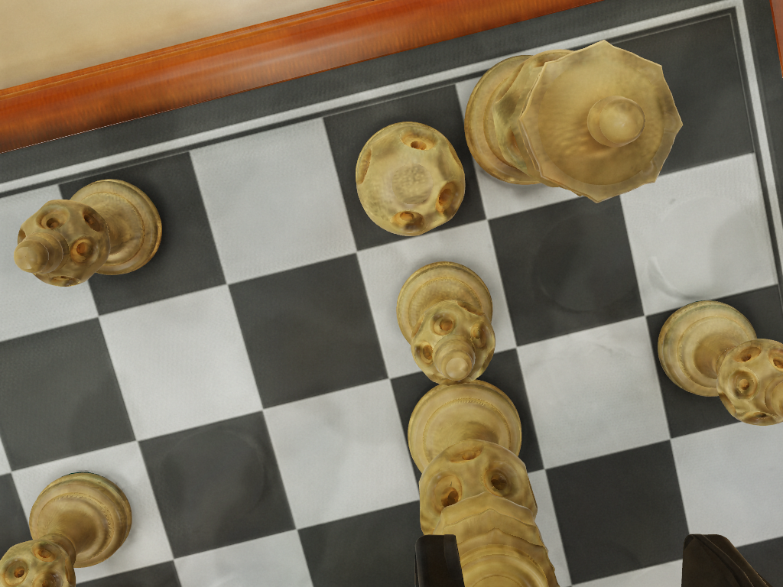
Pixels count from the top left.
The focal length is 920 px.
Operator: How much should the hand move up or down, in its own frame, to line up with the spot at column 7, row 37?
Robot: It's 11.1 centimetres up.
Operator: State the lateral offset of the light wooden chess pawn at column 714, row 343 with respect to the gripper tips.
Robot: Estimate: 6.1 centimetres to the right.
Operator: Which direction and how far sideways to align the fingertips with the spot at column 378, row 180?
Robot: Estimate: 3.4 centimetres to the left.
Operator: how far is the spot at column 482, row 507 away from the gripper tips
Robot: About 3.7 centimetres.
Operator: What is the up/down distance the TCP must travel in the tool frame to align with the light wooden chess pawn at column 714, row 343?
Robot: Offset is 2.3 centimetres up.
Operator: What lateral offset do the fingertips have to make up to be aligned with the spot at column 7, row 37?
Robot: Roughly 14.7 centimetres to the left.
